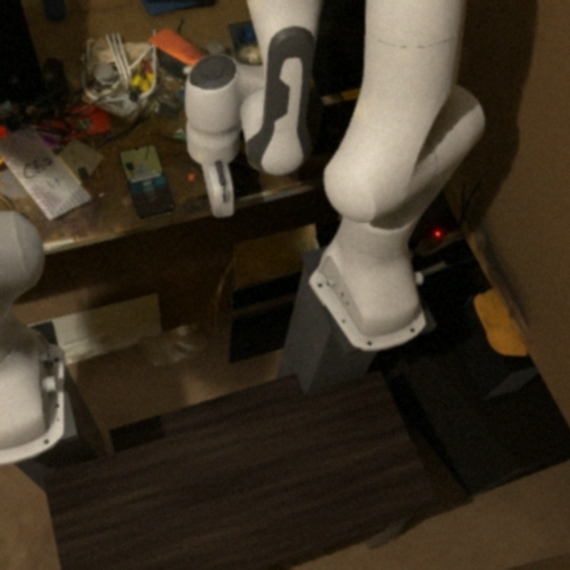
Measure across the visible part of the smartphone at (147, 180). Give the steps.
Actual size ≈ 7.3 cm
Edges: (128, 187), (164, 175)
Apparent size = √((164 - 128)² + (187 - 175)²) = 38 px
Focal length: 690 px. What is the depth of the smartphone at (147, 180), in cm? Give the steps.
Depth = focal length · actual size / apparent size = 690 · 7.3 / 38 = 132.6 cm
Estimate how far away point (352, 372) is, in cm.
152.7
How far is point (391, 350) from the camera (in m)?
1.75
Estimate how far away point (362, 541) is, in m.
1.71
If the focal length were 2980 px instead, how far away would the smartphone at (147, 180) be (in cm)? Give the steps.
Depth = focal length · actual size / apparent size = 2980 · 7.3 / 38 = 572.5 cm
